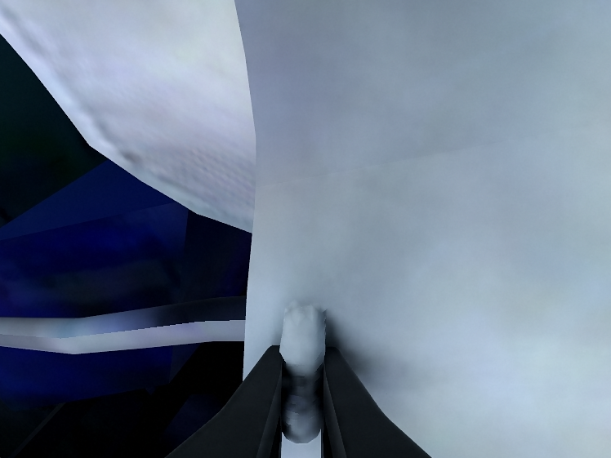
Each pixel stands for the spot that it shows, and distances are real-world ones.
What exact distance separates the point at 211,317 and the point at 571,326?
14.18 inches

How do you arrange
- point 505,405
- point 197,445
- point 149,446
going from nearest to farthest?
1. point 197,445
2. point 505,405
3. point 149,446

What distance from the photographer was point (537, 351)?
106 millimetres

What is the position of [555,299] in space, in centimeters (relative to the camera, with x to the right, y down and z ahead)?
(5.0, 1.4, 10.0)

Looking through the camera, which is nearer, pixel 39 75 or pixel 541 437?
pixel 541 437

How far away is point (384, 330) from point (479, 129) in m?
0.046

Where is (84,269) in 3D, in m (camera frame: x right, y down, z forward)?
(-0.330, 0.060, 0.750)

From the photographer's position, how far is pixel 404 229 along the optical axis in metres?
0.097

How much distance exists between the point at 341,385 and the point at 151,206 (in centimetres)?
55.0

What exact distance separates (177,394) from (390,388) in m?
1.441

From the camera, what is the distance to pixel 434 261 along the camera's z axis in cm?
9.9

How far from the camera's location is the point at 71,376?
101.1 cm

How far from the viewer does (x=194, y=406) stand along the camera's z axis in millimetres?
1792

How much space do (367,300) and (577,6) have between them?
63 mm

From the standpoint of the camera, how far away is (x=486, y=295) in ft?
0.333

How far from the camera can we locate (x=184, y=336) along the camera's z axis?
45.4cm

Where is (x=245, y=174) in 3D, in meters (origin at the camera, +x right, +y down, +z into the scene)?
(-0.021, -0.019, 0.174)

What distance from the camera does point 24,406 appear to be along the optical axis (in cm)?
131.5

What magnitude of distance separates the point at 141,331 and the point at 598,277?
0.446 metres

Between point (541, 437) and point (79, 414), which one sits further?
point (79, 414)

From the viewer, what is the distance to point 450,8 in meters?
0.077

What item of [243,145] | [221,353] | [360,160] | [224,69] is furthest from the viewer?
[221,353]

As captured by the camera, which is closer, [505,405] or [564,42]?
[564,42]
